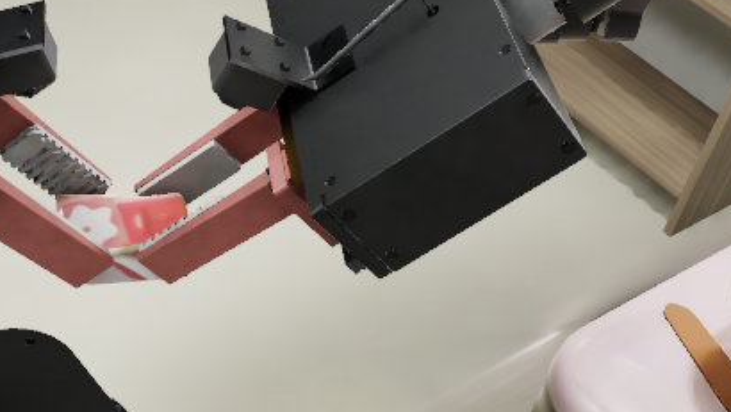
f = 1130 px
Question: please estimate depth for the spot at (56,377)
A: 1.93 m
B: 1.36 m
C: 0.96 m
Answer: B

Question: distance camera the spot at (259,168)
A: 1.18 m
B: 2.20 m
Answer: B

Question: What's the camera depth reading for the spot at (106,366)?
A: 3.74 m
B: 0.84 m
C: 1.77 m
Answer: C

Question: From the camera's viewpoint, is the spot at (562,125) closer in than the spot at (423,286)?
A: No
B: Yes
Answer: B

Question: How big is the depth gap between the spot at (311,252) and the spot at (348,136)?
A: 1.00 m
B: 1.66 m
Answer: B

